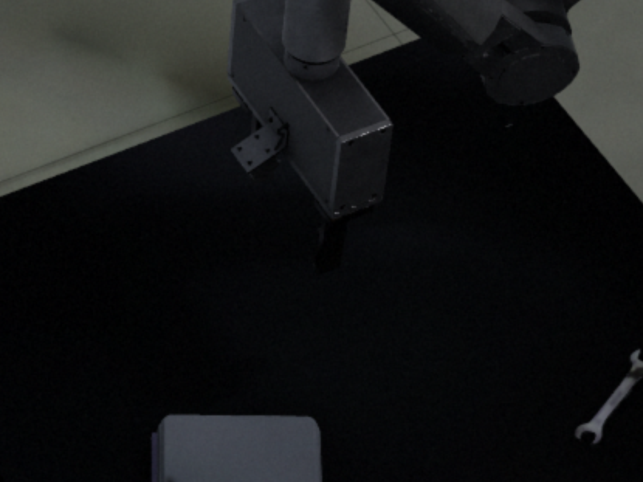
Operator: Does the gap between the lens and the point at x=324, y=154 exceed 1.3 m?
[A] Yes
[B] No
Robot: [A]
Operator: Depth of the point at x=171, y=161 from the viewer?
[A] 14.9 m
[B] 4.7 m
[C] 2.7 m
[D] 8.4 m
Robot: [C]
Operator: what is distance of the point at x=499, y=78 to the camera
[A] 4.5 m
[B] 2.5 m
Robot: [B]
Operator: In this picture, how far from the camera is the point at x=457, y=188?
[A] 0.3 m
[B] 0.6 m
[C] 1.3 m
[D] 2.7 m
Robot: [D]
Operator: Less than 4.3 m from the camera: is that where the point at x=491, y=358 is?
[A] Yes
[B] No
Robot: [A]
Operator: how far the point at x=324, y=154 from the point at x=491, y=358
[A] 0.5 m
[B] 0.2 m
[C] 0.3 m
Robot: [C]
